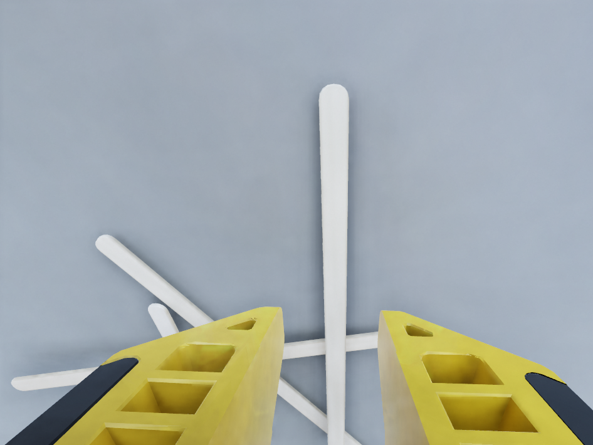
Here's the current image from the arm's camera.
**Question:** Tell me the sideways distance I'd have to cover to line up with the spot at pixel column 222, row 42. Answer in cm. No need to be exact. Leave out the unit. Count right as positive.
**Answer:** -2

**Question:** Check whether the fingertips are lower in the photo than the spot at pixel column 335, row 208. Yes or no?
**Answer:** Yes.

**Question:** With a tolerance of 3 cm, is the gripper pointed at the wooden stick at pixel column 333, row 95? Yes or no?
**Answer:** No.

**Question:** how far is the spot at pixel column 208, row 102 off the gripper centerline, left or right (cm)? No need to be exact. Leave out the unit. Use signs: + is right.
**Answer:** -3

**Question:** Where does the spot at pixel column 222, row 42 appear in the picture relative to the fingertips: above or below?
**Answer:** Above.

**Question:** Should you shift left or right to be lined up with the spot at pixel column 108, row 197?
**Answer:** left

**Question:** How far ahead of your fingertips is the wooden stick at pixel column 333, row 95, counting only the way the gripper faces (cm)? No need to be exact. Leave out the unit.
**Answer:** 2

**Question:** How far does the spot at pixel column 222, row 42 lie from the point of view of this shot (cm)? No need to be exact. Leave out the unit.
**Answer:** 8

